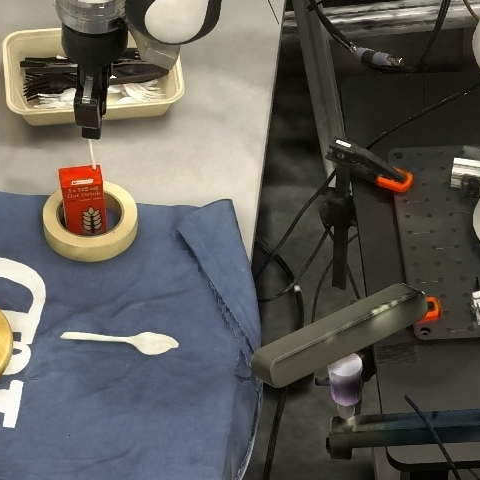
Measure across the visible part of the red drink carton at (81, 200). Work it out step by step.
Actual size ~ 4.8 cm
Edge pixels: (63, 202), (103, 198)
Size in pixels = sqrt((103 - 63)**2 + (202 - 198)**2) = 40 px
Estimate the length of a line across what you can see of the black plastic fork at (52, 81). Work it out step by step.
Actual size ~ 6.0 cm
Edge pixels: (26, 86), (72, 79)
Size in pixels = sqrt((72 - 26)**2 + (86 - 79)**2) = 47 px
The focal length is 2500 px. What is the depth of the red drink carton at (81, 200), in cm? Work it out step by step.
Distance = focal length * actual size / size in pixels = 2500 * 4.8 / 40 = 300.0 cm
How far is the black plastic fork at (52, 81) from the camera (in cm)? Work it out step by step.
Distance = focal length * actual size / size in pixels = 2500 * 6.0 / 47 = 319.1 cm
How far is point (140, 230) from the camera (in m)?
2.987
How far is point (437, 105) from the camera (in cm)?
293.3
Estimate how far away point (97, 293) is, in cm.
292.0
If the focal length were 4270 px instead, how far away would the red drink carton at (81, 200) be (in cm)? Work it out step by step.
Distance = focal length * actual size / size in pixels = 4270 * 4.8 / 40 = 512.4 cm
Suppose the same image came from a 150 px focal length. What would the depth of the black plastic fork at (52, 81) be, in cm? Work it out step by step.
Distance = focal length * actual size / size in pixels = 150 * 6.0 / 47 = 19.1 cm
